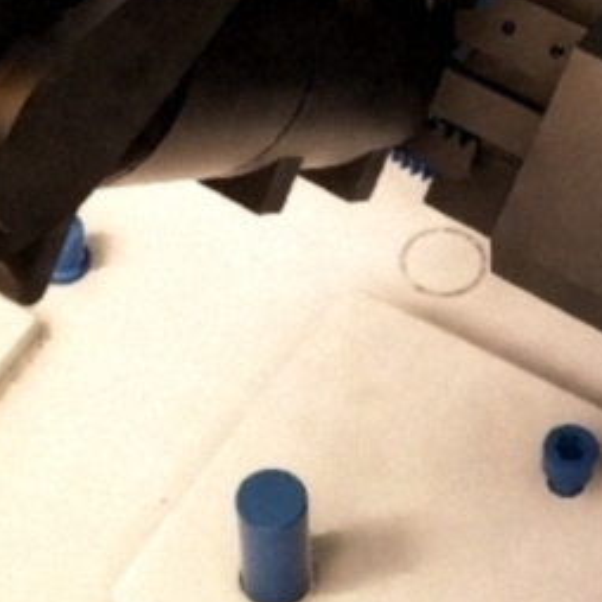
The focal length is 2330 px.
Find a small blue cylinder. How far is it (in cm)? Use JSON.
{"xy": [285, 553], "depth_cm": 51.8}
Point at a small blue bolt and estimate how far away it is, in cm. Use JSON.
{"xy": [577, 449], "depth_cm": 54.6}
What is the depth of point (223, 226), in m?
0.625
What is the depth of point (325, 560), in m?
0.544
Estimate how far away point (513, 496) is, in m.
0.551
